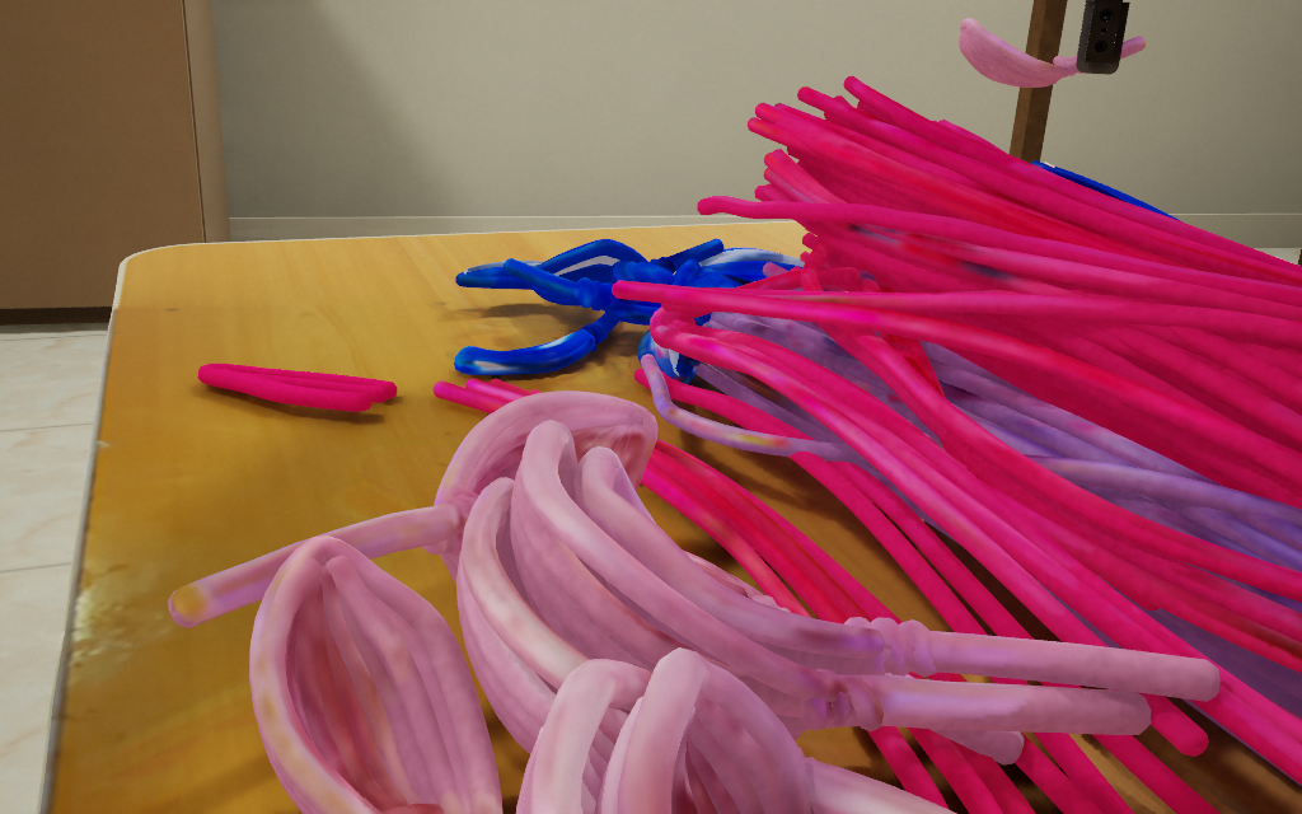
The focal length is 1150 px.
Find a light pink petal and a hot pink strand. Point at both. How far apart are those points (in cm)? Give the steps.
Light pink petal: pixel (998, 64), depth ≈ 62.0 cm
Hot pink strand: pixel (926, 471), depth ≈ 27.6 cm
Offset across the image ≈ 23.4 cm
Depth offset = 62.0 − 27.6 = 34.4 cm
Distance = √(offset across the image² + depth offset²) = √(23.4² + 34.4²) = 41.6 cm
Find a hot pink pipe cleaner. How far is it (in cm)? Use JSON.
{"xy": [744, 557], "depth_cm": 30.2}
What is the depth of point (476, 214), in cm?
245.5
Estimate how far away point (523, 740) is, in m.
0.20
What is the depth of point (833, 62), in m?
2.53
